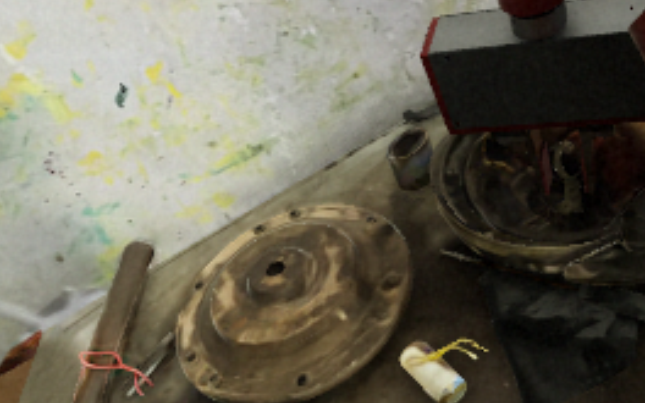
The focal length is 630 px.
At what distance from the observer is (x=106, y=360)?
620mm

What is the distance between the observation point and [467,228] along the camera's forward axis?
1.640 feet

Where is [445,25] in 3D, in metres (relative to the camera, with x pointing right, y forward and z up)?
(0.089, 0.448, 0.121)

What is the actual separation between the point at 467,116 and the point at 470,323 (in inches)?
6.61

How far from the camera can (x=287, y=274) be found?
21.42 inches

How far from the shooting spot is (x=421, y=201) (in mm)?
633

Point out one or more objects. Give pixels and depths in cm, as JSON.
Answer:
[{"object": "small white cylinder", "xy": [414, 357], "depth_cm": 46.4}, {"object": "black cloth", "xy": [585, 352], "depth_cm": 42.7}, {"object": "brown circular metal cover", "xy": [272, 284], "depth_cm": 54.2}]

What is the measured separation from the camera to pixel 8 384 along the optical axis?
2.234 feet

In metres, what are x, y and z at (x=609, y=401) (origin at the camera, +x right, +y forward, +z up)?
(0.203, 0.401, -0.142)

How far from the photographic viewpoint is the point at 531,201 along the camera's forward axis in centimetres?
56.2

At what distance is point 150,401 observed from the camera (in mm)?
584

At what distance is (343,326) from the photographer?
512mm
